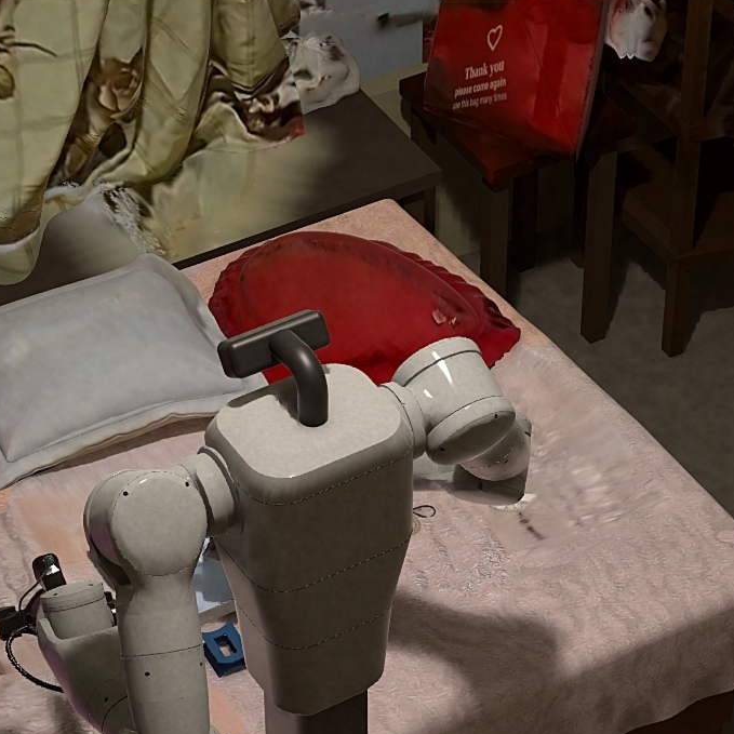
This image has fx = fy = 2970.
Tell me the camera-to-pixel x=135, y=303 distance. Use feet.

14.7

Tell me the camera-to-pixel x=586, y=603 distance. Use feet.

13.6

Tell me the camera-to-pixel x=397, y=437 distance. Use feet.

10.9

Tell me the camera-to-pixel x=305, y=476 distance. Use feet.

10.7

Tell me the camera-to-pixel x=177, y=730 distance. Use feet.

10.8

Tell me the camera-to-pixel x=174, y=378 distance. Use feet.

14.4

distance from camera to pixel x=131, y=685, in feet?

10.8

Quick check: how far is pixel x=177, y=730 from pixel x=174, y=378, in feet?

3.8

